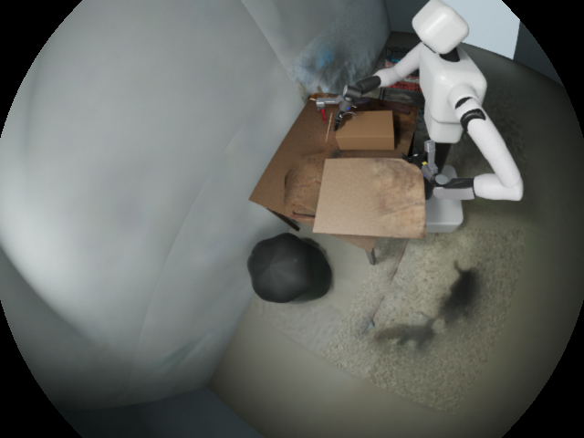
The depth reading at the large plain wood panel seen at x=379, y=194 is 36.6 inches.
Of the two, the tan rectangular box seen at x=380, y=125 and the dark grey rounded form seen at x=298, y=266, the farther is the dark grey rounded form.
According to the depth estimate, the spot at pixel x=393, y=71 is 30.0 inches from the camera.
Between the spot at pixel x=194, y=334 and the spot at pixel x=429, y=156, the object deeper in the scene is the spot at pixel x=194, y=334.
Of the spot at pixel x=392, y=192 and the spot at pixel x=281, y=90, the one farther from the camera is the spot at pixel x=281, y=90.
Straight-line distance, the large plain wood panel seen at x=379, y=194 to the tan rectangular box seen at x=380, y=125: 14.6 inches.
